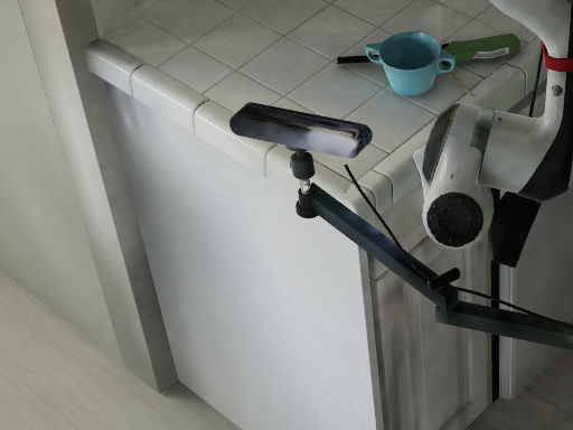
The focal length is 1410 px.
What depth does the camera see the surface at (263, 164) at? A rough figure will do.
Answer: 7 ft
From this vantage point, how far off is the surface at (55, 326)? A rough figure will do.
Answer: 10 ft
Would the surface at (5, 245) be farther from the viewpoint than the surface at (233, 81)?
Answer: yes
